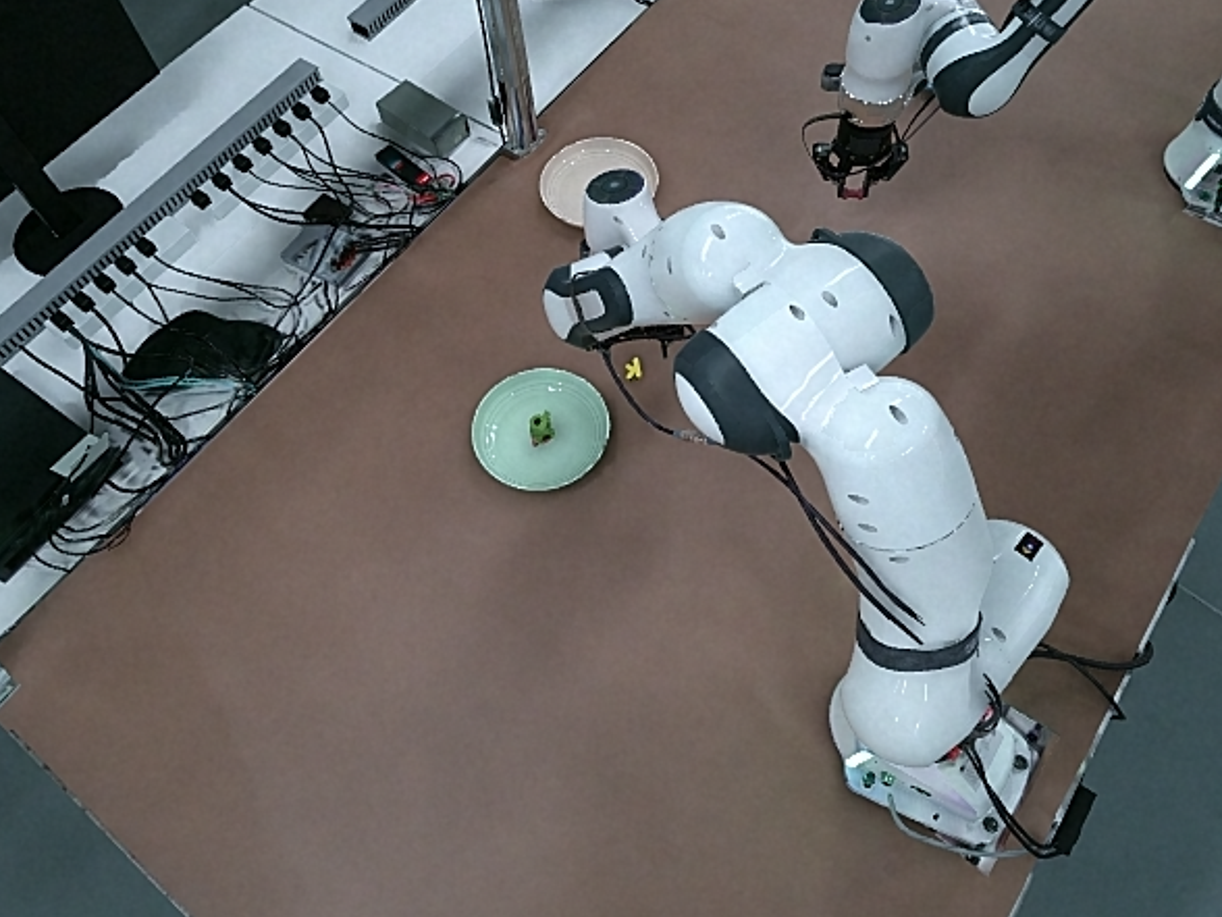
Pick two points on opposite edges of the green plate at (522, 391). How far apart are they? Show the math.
True size ≈ 19.8 cm
Edge pixels: (471, 429), (608, 429)
Size in the image = 608 - 471 = 137 px
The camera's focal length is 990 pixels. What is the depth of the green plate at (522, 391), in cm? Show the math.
Distance = focal length · true size / size in the image = 990 · 19.8 / 137 = 143.1 cm
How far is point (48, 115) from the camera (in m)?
1.636
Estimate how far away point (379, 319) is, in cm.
158.8
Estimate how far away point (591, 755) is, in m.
1.207
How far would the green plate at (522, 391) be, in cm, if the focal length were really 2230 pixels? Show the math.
Distance = focal length · true size / size in the image = 2230 · 19.8 / 137 = 322.3 cm
